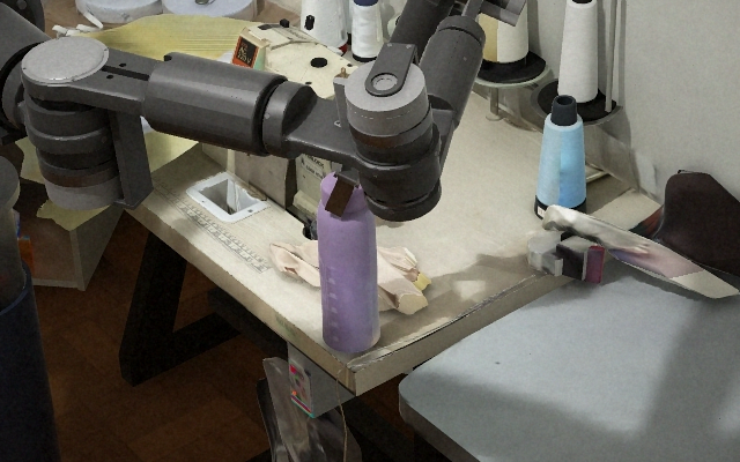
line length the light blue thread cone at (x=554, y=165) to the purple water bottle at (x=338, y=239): 41 centimeters
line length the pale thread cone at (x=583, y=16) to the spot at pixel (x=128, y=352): 132 centimeters
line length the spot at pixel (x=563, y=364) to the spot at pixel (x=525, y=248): 23 centimeters
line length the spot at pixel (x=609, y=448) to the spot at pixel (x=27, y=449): 82 centimeters
